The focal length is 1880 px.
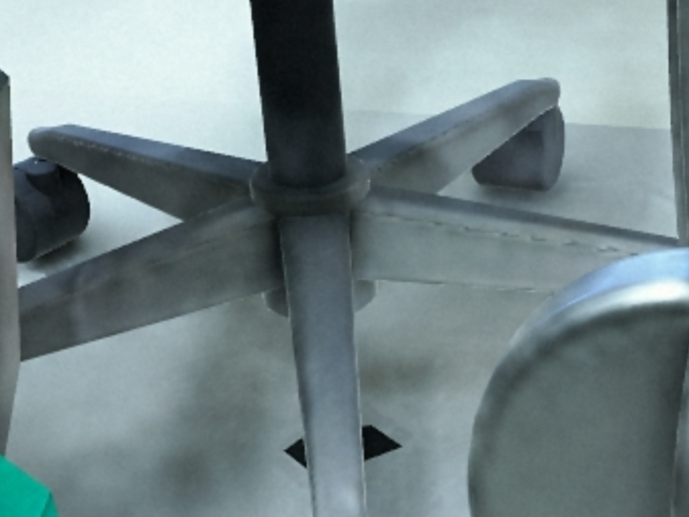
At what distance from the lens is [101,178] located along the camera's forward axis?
4.319ft

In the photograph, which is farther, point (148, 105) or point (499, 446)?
point (148, 105)

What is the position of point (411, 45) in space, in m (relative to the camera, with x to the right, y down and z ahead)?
(0.062, -0.195, 1.733)

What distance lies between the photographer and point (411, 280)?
1.139 meters

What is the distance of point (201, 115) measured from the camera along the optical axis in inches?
63.84

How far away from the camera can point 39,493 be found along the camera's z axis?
72.8 centimetres

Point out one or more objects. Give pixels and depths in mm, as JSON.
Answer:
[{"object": "office chair", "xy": [315, 197], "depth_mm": 1113}]

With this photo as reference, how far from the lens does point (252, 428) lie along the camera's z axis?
1162 mm

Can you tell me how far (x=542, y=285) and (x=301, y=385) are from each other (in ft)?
0.648

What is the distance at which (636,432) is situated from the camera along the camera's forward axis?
162mm

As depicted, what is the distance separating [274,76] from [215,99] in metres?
0.564

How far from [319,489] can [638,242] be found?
0.290 m

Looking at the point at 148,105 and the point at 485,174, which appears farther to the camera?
the point at 148,105

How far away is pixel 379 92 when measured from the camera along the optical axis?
1.637m

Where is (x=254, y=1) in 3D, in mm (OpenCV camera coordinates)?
(-51, -147, 1082)

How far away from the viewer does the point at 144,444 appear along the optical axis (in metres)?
1.156

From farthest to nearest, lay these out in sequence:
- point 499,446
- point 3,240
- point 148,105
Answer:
point 148,105 → point 3,240 → point 499,446

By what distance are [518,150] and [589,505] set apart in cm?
123.9
